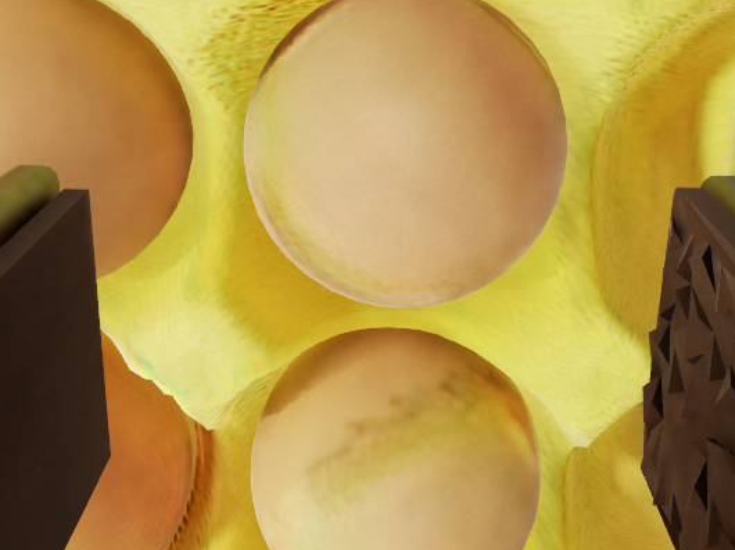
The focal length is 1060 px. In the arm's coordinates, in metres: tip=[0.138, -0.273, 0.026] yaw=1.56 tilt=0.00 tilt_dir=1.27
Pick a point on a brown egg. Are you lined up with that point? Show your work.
Brown egg: pixel (430, 522)
Where the gripper would land: (378, 205)
Gap right in the image ≈ 0.007 m
Gap up in the image ≈ -0.044 m
Image right, in the arm's axes = (cos(yaw), sin(yaw)) = (cos(1.56), sin(1.56)) = (0.011, 1.000)
Image up, in the arm's axes = (-sin(yaw), cos(yaw)) = (-1.000, 0.011)
Move = gap right × image right + gap up × image up = 0.007 × (0.011, 1.000) + (-0.044) × (-1.000, 0.011) = (0.044, 0.007) m
New position = tip + move = (0.138, -0.273) + (0.044, 0.007) = (0.182, -0.266) m
Distance to move = √(0.044² + 0.007²) = 0.045 m
Lined up (within 0.02 m)? 0.045 ≥ 0.02, so no
